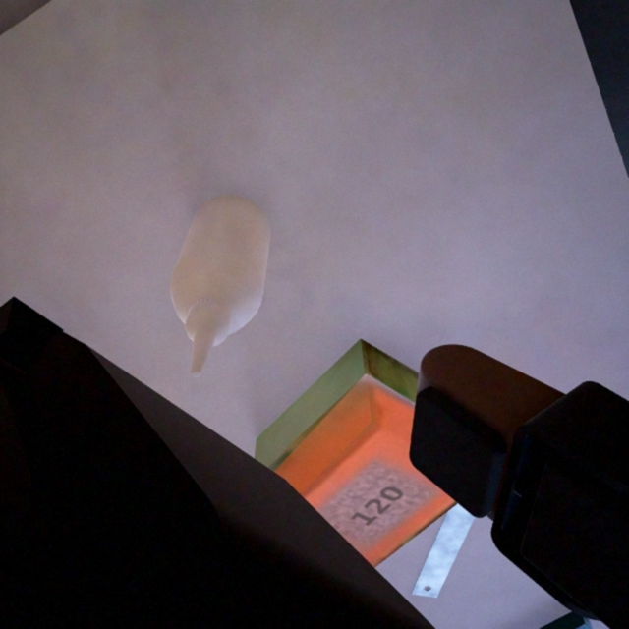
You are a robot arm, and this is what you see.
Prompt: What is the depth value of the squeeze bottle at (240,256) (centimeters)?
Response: 26.3

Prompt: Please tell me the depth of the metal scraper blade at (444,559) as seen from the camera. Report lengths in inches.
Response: 17.4

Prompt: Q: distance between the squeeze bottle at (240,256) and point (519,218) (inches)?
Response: 5.5

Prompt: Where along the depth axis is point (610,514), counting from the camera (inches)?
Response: 4.4

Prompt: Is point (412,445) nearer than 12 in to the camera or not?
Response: Yes.

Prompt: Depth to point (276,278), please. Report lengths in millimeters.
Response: 337

